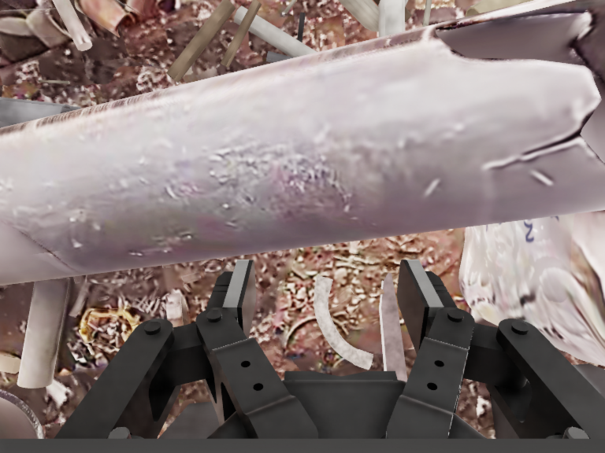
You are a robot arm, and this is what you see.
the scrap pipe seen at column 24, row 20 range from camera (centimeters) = 58.2
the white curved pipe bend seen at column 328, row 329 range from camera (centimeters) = 59.2
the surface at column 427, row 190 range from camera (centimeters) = 20.9
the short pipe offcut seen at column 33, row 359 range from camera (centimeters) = 58.5
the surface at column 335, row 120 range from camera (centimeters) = 20.7
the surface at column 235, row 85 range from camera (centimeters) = 23.3
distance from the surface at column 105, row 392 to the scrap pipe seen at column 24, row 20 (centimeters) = 65.8
